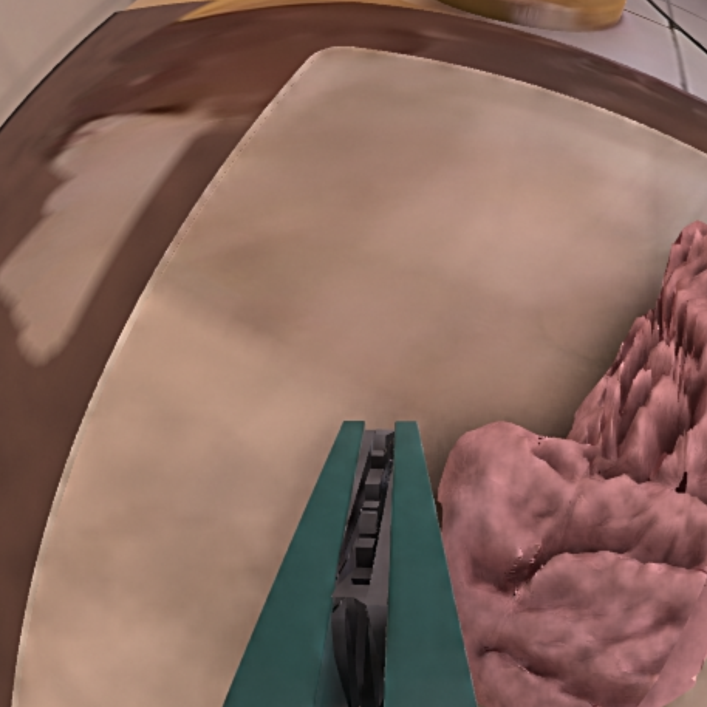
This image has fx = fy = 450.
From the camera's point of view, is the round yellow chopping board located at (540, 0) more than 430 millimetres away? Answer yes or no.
no
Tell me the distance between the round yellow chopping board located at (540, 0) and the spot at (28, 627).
412 millimetres
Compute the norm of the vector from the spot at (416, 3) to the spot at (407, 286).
265 millimetres
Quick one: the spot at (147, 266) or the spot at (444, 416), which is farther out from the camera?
the spot at (147, 266)
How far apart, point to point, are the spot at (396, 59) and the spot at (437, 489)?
170 millimetres
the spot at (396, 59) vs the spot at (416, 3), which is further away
the spot at (416, 3)
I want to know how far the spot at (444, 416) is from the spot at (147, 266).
144 millimetres
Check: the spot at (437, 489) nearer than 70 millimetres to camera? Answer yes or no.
no
